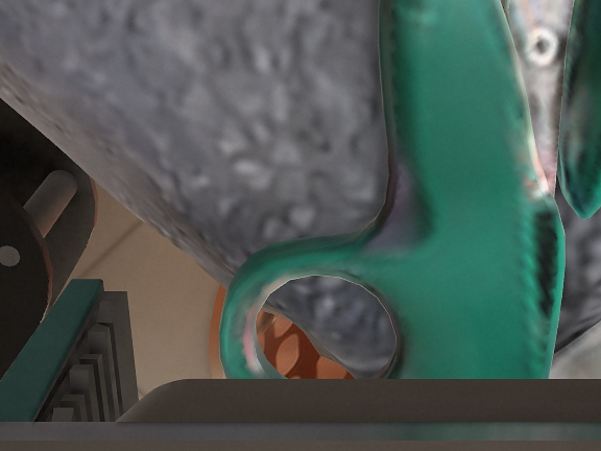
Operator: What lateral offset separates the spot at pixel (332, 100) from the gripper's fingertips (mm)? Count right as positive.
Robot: -5
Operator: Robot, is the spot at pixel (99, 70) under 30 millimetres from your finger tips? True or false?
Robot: false
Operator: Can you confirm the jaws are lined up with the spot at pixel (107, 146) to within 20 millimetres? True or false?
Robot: false
